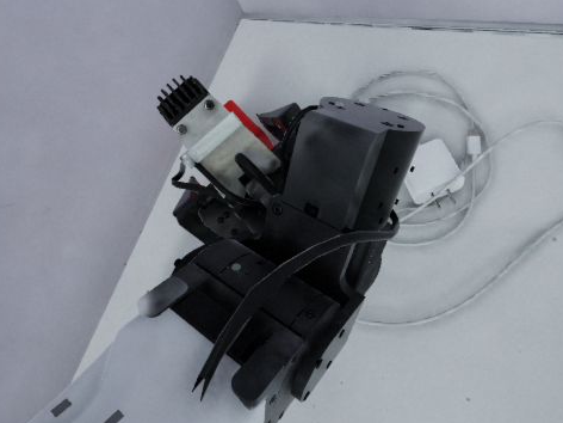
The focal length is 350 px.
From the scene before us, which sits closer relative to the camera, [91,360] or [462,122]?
[462,122]

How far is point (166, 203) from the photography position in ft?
1.387

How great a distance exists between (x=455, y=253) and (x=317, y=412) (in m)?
0.180

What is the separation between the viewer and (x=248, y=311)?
0.389 ft

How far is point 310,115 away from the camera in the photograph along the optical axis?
16.4cm

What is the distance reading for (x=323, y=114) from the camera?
0.165 meters

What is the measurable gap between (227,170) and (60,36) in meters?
0.197

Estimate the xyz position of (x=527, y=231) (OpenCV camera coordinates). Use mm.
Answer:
(201, 16, 293)

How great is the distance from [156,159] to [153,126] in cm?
4.1

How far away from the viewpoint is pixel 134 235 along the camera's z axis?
1.404 feet

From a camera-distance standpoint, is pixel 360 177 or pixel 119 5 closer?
pixel 360 177

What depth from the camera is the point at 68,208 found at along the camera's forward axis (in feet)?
1.122

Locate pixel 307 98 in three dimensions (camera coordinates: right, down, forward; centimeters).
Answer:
(2.9, -12.9, 40.0)

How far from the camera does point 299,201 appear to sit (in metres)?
0.178

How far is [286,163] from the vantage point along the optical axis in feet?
0.632

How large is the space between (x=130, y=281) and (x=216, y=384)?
32.6 centimetres

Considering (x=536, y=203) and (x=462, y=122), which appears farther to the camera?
(x=462, y=122)
